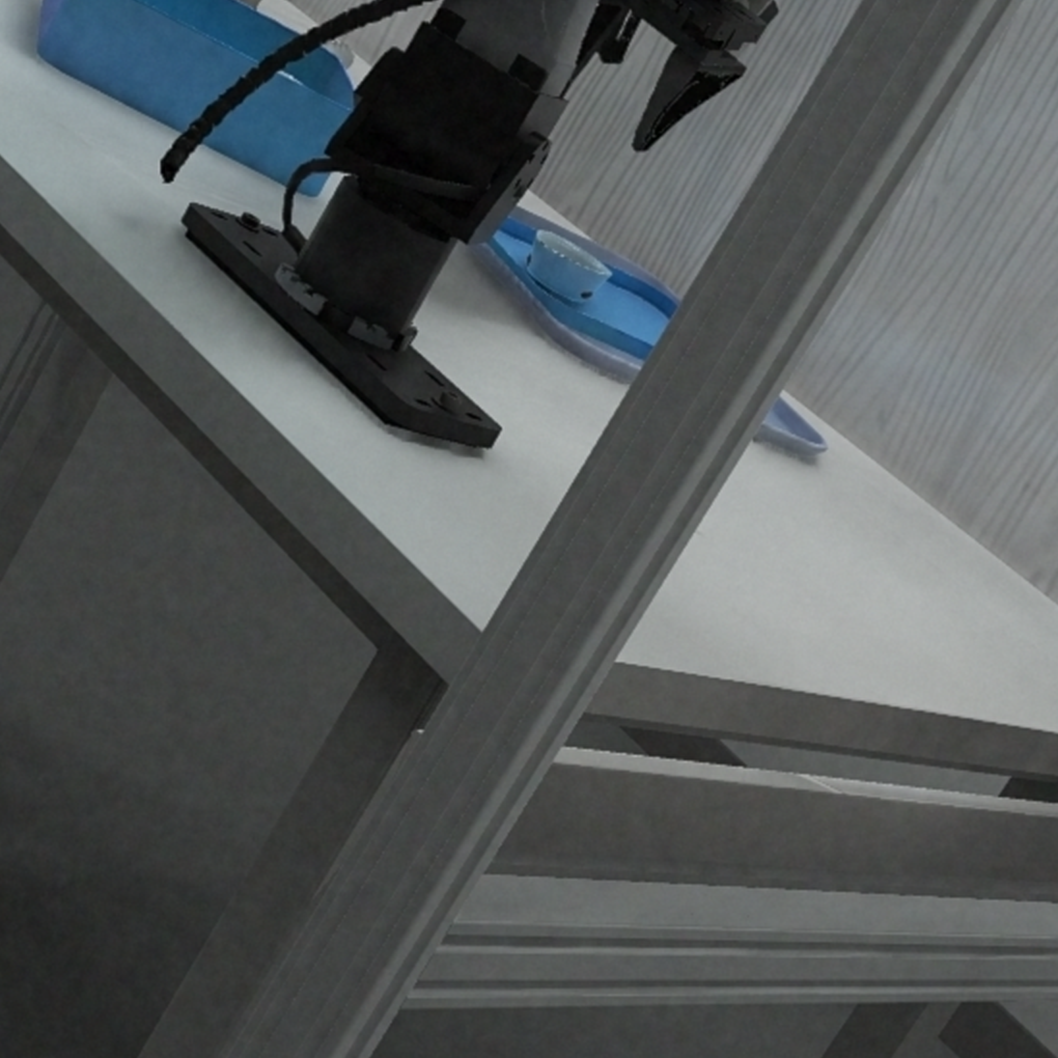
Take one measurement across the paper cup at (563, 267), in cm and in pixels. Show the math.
Actual size ≈ 4.9 cm
Opposite edges: (533, 247), (596, 289)
Apparent size = sqrt((596 - 533)^2 + (289 - 247)^2) = 76 px
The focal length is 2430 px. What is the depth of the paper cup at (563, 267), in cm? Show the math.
Depth = focal length * actual size / apparent size = 2430 * 4.9 / 76 = 156.7 cm
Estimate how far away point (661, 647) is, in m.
1.014
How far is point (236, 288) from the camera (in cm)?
116.2
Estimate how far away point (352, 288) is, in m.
1.129
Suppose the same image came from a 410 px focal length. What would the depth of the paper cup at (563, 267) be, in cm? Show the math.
Depth = focal length * actual size / apparent size = 410 * 4.9 / 76 = 26.4 cm
